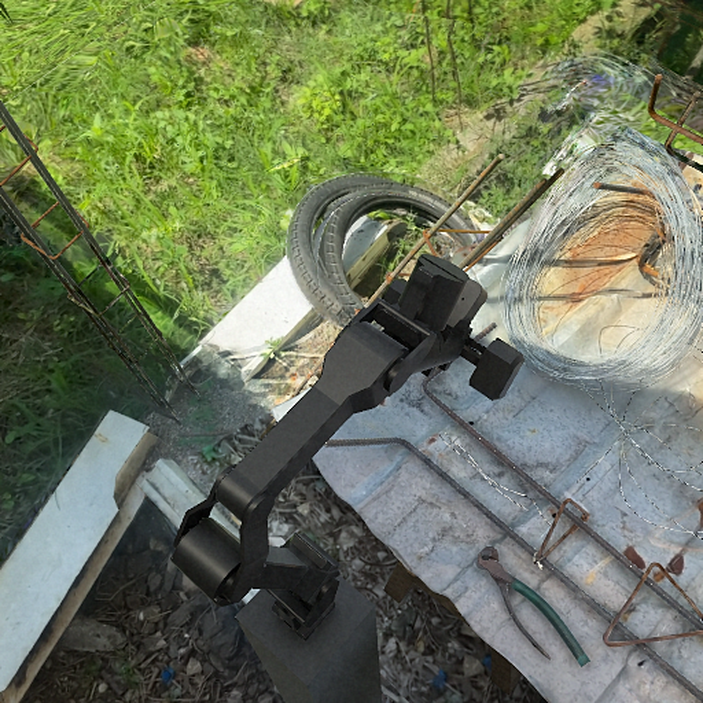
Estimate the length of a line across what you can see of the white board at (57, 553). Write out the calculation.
Physical size ≈ 21.8 cm
Edge pixels: (23, 532), (95, 577)
Size in pixels = sqrt((95 - 23)^2 + (577 - 532)^2) = 85 px
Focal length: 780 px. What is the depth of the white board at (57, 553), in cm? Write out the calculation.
Distance from the camera = focal length * physical size / size in pixels = 780 * 21.8 / 85 = 200.0 cm
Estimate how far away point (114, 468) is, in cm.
207.9
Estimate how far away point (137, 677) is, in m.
1.934
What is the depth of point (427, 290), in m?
0.782
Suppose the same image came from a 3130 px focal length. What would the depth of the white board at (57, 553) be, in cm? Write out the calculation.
Distance from the camera = focal length * physical size / size in pixels = 3130 * 21.8 / 85 = 802.8 cm
